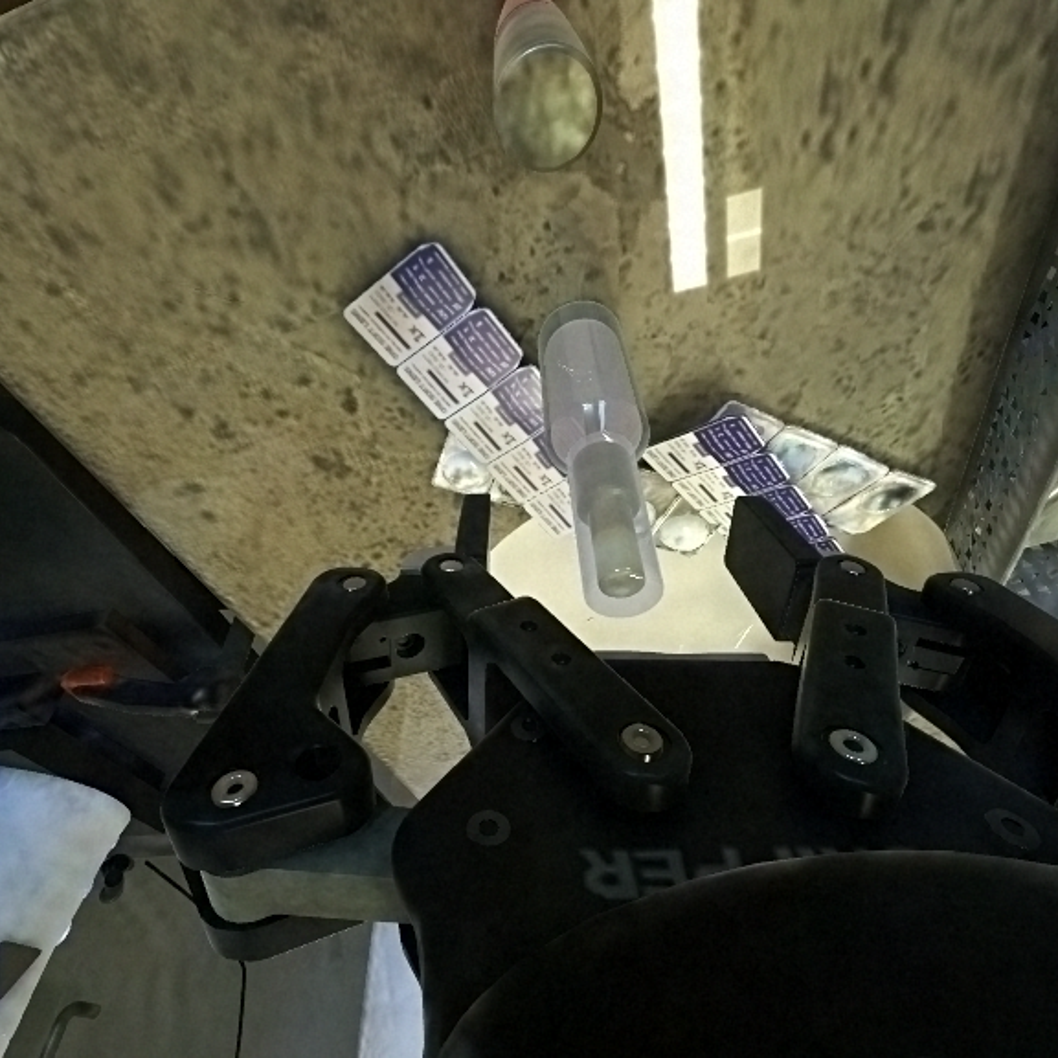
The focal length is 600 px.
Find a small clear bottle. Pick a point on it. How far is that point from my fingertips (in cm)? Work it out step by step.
Where the fingertips would meet: at (606, 517), depth ≈ 17.1 cm
Small clear bottle: at (577, 353), depth ≈ 20.2 cm
Forward = object depth - fingertip depth = 20.2 - 17.1 = 3.1 cm
Right of the fingertips ≈ -0.4 cm
Down from the fingertips ≈ -5.6 cm
Total distance = sqrt(forward^2 + right^2 + down^2) = sqrt(3.1^2 + (-0.4)^2 + (-5.6)^2) = 6.4 cm
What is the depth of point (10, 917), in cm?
39.3
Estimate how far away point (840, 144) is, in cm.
19.2
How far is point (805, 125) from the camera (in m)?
0.188
